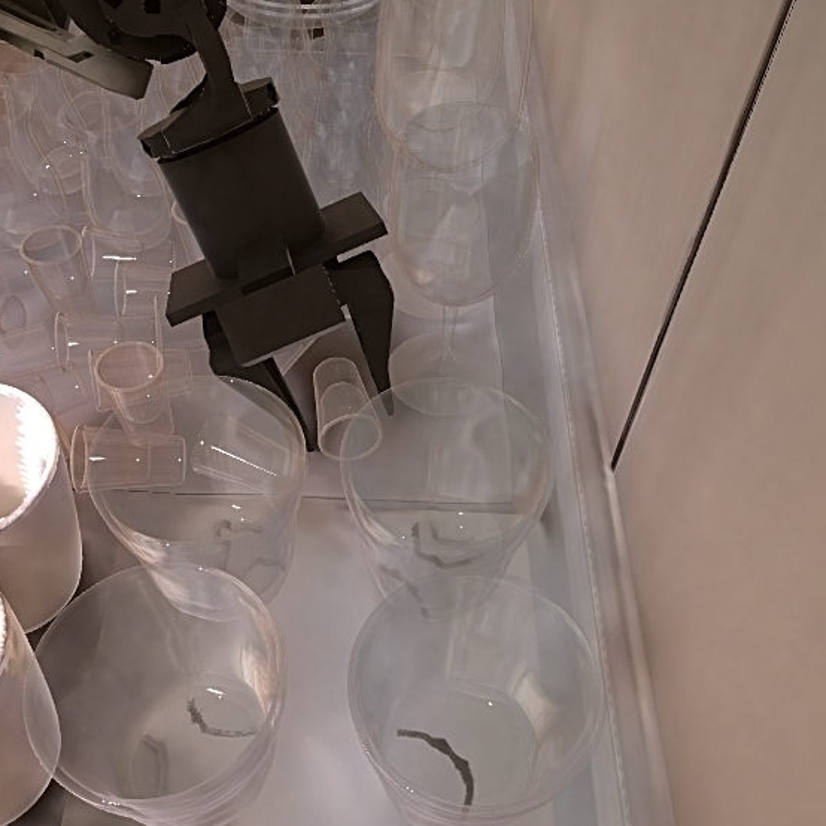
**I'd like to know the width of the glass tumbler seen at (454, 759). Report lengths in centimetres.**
Approx. 8.6 centimetres

